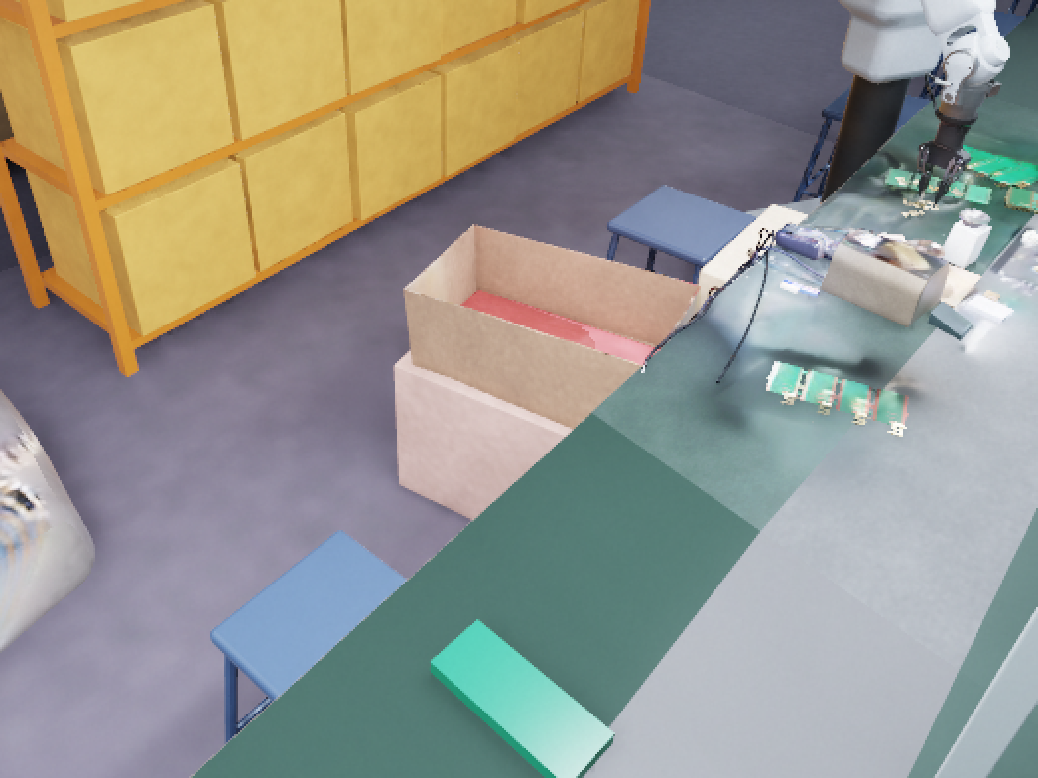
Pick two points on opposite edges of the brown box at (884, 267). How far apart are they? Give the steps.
True size ≈ 13.1 cm
Opposite edges: (867, 309), (896, 240)
Size in pixels = sqrt((896 - 867)^2 + (309 - 240)^2) = 75 px
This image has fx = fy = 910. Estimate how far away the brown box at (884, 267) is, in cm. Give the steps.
Depth = focal length * true size / size in pixels = 910 * 13.1 / 75 = 158.9 cm
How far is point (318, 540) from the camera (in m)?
2.155
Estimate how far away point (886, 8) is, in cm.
210.7
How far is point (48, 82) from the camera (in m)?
2.147
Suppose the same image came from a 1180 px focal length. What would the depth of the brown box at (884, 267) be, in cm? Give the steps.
Depth = focal length * true size / size in pixels = 1180 * 13.1 / 75 = 206.1 cm
